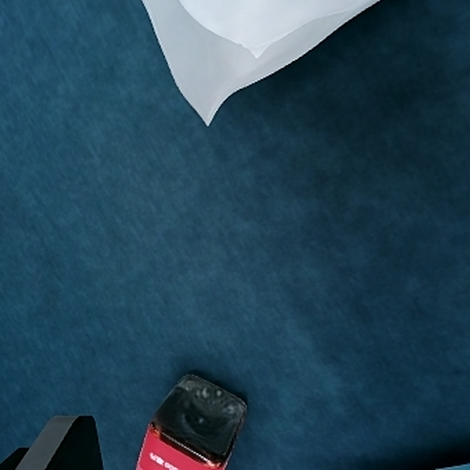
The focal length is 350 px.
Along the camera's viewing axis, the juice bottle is 22.0 cm out.
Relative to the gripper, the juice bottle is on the left.
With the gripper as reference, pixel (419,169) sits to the right.
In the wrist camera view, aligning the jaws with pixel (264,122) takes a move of 0.5 cm to the left and 6.2 cm up.
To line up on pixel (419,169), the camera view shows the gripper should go up.
